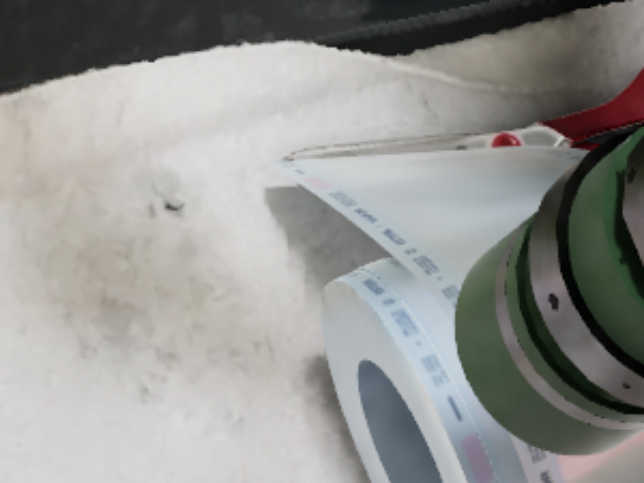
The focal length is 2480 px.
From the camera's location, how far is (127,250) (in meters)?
0.952

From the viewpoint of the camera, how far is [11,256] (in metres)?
0.950

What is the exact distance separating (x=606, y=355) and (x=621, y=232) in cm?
3.1

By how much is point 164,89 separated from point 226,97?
2.5 cm

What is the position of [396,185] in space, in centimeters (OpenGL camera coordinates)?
(2.7, 2.0, -89.3)

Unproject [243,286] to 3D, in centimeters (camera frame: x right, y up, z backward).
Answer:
(-3.0, -1.7, -94.9)

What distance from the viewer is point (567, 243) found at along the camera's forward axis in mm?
593

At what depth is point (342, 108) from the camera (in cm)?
97.5

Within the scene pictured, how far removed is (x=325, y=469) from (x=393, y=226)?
0.377 ft

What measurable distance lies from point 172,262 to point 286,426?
7.8cm

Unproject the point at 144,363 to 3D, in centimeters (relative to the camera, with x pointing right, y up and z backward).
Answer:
(-6.7, -4.6, -93.7)

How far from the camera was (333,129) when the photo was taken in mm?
974

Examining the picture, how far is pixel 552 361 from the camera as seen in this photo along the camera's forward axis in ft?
2.014

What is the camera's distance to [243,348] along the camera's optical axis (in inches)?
37.02

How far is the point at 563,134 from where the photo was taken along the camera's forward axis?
96.8 cm

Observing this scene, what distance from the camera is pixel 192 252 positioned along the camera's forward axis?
37.51 inches

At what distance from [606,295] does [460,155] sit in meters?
0.350
